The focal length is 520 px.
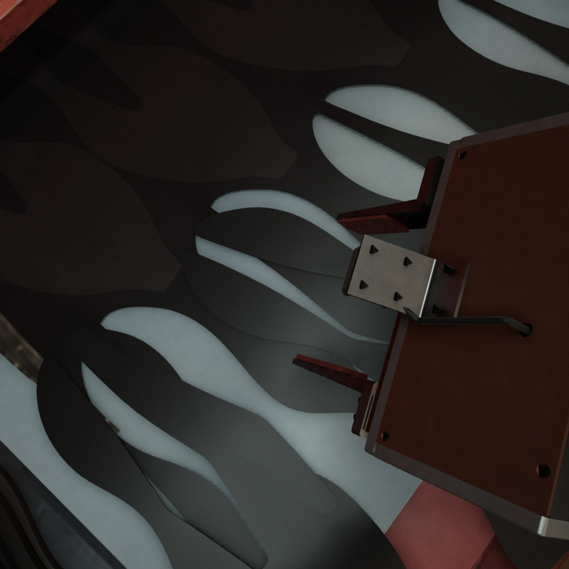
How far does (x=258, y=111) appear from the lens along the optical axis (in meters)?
0.408

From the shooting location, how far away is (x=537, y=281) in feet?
0.613

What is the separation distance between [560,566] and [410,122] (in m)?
0.329

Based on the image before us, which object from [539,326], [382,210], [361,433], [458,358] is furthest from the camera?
[382,210]

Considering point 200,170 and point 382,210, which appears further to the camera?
point 200,170

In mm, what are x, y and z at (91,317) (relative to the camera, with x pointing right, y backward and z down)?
(-140, -374, 24)

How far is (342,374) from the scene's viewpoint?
0.271 meters

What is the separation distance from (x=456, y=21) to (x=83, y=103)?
1.023ft

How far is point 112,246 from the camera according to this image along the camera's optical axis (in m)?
0.389

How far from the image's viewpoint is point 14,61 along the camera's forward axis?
44.5cm

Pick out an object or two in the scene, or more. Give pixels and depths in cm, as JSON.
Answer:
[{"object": "sole", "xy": [20, 502], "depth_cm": 37.7}]

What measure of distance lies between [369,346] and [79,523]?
246 millimetres

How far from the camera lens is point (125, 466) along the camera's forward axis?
34.1 centimetres

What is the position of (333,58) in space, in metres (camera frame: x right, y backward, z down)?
(0.040, -0.416, -0.183)

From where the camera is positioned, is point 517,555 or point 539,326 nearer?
point 539,326

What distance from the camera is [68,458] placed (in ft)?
1.132

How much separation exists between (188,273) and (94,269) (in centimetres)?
7.2

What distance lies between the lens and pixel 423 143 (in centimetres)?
38.8
